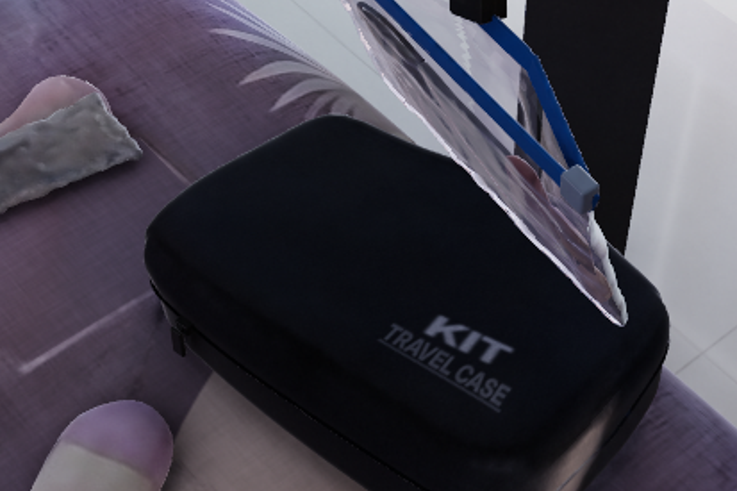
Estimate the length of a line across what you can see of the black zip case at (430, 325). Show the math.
Physical size ≈ 26.6 cm
Edges: (212, 169), (614, 456)
Size in the image = √((614 - 212)² + (456 - 169)²) = 494 px
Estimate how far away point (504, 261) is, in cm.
71.9
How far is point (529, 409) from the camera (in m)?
0.653
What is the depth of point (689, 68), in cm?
161.1
